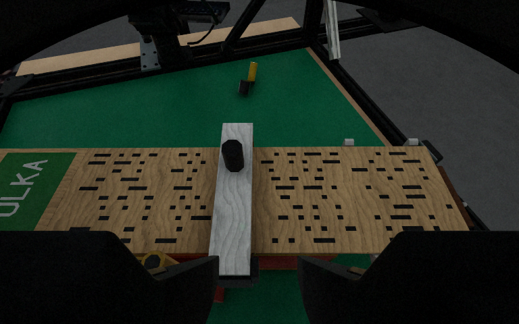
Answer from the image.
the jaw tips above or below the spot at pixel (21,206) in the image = below
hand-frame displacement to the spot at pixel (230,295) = 3.7 cm to the left, then 10.5 cm down, then 20.0 cm forward
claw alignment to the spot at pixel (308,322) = 6.0 cm to the right, then 13.0 cm down
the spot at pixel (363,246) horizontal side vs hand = right
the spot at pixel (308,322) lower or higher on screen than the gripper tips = lower
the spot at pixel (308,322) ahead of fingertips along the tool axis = 18.6 cm
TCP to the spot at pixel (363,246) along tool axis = 8.5 cm
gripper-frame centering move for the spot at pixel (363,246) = 8.7 cm to the right, then 1.2 cm down
